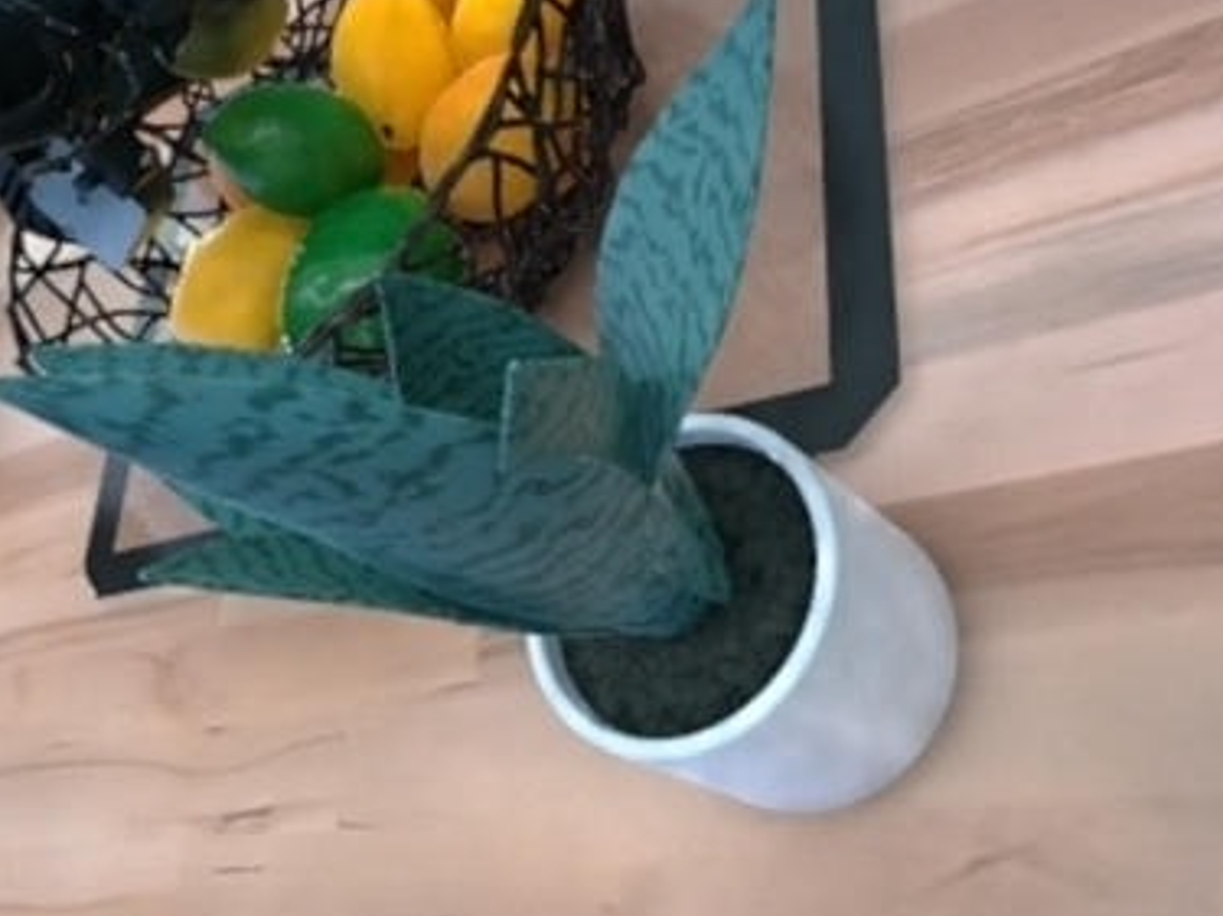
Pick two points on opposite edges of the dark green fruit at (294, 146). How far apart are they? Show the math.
True size ~ 5.9 cm
Opposite edges: (230, 178), (366, 111)
Apparent size = sqrt((366 - 230)**2 + (178 - 111)**2) = 152 px
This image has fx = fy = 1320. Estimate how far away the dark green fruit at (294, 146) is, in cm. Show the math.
Distance = focal length * true size / apparent size = 1320 * 5.9 / 152 = 51.2 cm
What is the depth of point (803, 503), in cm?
33.3
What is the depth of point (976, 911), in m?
0.34
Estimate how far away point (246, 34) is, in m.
0.52
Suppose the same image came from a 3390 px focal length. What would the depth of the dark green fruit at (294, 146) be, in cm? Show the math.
Distance = focal length * true size / apparent size = 3390 * 5.9 / 152 = 131.6 cm
